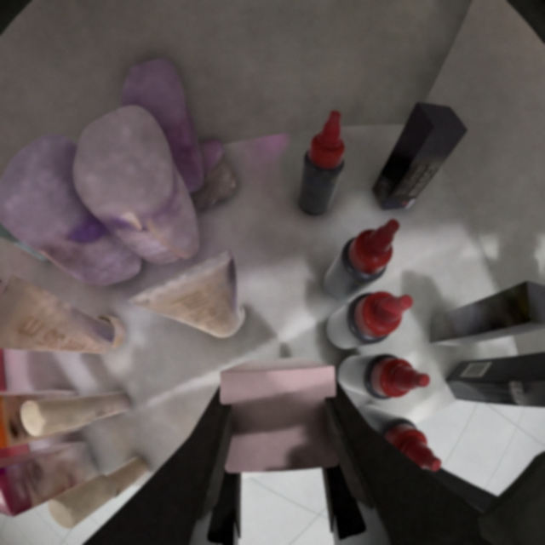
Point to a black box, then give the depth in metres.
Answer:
(403, 183), 0.191 metres

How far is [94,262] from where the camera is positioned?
0.516 feet

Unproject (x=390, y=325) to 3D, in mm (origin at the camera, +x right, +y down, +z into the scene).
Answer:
(59, 26, 125)

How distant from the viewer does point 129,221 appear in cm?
13.3

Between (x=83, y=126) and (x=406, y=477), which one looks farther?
(x=83, y=126)

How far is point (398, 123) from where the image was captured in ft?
0.898

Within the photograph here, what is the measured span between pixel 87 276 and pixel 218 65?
0.624 feet

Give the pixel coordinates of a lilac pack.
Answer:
(121,144)

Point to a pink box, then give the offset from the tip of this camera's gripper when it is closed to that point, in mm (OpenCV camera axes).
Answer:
(266, 436), offset (-4, 9, -24)

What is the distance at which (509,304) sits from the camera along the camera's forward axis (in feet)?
0.364

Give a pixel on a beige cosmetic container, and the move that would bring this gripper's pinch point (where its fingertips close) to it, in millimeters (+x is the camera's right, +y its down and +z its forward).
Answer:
(184, 295), offset (-36, -32, 5)

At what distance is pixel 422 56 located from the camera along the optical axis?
0.582ft

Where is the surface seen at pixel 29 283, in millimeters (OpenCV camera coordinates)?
(-119, 6, 95)

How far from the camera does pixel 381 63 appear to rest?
18.8 centimetres

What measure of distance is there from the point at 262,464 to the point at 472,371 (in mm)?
182

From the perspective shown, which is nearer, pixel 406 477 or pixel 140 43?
pixel 406 477

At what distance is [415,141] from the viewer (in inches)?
6.04

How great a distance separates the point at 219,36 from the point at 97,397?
267mm

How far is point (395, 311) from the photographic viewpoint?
0.110 m

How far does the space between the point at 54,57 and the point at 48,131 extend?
0.075m
